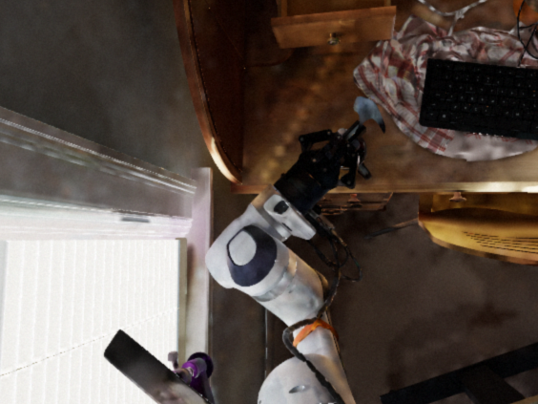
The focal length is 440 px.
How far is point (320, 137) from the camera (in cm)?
76.3
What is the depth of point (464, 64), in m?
0.86
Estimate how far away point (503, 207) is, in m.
1.08
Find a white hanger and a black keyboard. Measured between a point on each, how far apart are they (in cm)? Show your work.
White hanger: at (458, 14), depth ≈ 91.7 cm
Black keyboard: at (506, 113), depth ≈ 84.1 cm
Difference across the image ≈ 22.4 cm
Depth difference = 91.7 − 84.1 = 7.6 cm
Distance = √(difference across the image² + depth difference²) = √(22.4² + 7.6²) = 23.7 cm
